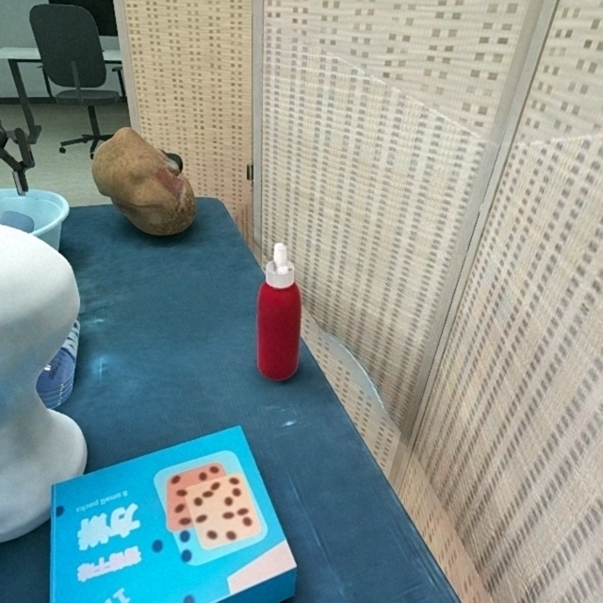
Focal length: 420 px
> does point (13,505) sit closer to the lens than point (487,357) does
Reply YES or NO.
YES
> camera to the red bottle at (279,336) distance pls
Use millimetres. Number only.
493
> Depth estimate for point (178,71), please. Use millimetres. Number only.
1270
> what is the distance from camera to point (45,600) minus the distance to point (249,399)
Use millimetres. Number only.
-182
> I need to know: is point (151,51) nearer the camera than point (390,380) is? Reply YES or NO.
NO
